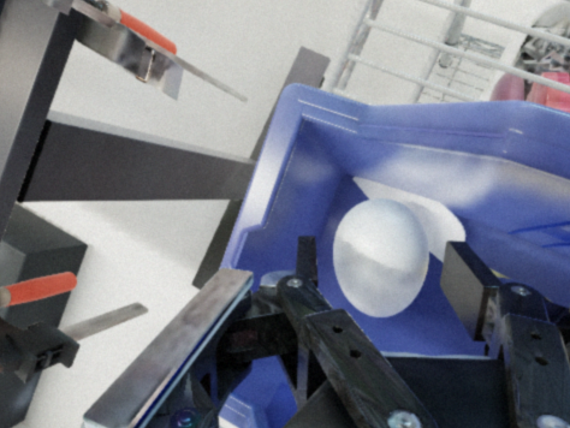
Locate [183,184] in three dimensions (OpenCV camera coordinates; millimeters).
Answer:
(-154, -45, 604)

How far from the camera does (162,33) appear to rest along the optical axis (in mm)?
1059

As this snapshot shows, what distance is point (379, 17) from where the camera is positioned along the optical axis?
2.944 feet

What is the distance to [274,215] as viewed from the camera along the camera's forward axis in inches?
6.72

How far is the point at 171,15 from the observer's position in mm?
1050

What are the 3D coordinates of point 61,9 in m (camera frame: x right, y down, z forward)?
(-0.110, -0.102, 0.199)

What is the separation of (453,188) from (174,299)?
3.350 ft

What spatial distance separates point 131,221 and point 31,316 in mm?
352

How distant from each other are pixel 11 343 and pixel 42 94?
0.202 meters

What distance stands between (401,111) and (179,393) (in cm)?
9.6

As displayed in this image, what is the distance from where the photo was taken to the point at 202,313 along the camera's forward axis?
0.324 ft

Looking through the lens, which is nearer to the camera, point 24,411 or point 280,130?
point 280,130

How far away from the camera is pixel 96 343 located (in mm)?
1156

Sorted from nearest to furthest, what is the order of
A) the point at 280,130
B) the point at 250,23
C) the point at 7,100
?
the point at 280,130
the point at 7,100
the point at 250,23

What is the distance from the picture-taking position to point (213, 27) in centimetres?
101.6

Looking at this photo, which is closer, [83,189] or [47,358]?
[47,358]

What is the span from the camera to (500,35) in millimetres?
827
